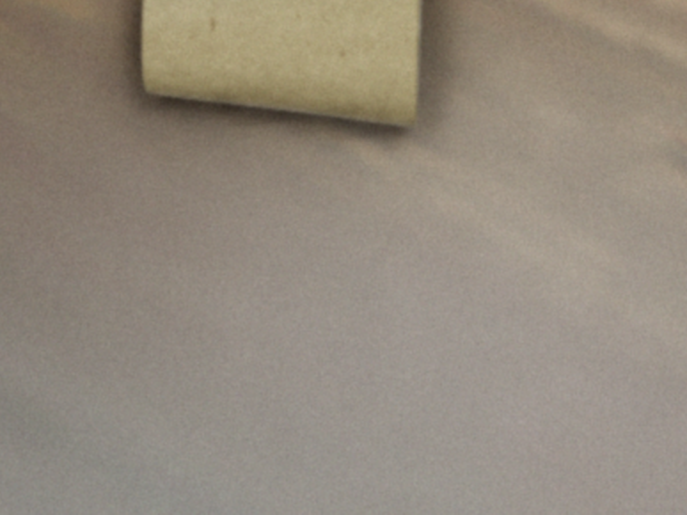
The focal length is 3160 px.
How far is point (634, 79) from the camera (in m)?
0.363
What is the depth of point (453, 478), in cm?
35.2
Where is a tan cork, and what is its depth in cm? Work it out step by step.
Pixel: (323, 9)
Endpoints: (142, 31), (420, 31)
Size in pixels = 420 - 142 = 278 px
Actual size ~ 3.1 cm
Depth = focal length * actual size / size in pixels = 3160 * 3.1 / 278 = 35.2 cm
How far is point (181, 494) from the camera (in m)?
0.352
